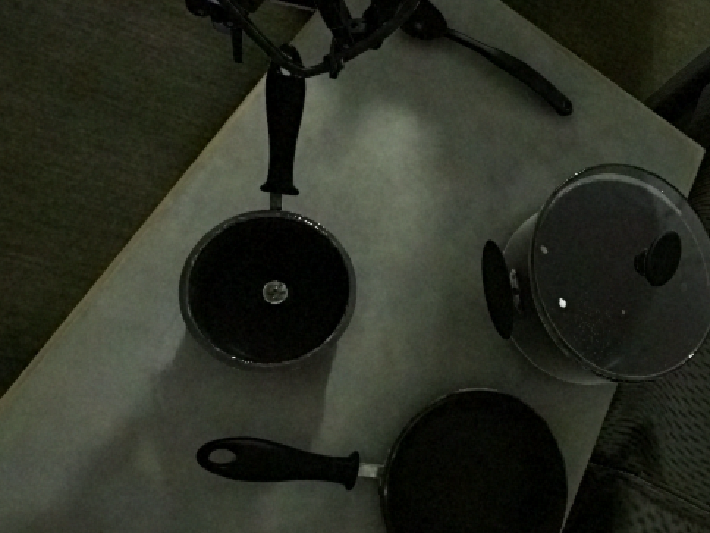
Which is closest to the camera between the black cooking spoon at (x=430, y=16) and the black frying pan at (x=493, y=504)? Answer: The black frying pan.
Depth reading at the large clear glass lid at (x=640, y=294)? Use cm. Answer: 43.8 centimetres.
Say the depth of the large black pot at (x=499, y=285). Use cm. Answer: 46.0 centimetres.
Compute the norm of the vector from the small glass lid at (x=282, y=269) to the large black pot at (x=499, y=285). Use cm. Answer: 21.0 centimetres.
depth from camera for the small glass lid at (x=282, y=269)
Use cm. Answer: 50.2 centimetres.
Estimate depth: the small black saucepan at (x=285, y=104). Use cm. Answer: 49.2 centimetres.
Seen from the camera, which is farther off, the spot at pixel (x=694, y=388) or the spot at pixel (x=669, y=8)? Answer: The spot at pixel (x=669, y=8).
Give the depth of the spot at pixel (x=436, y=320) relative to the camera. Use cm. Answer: 56.0 centimetres.
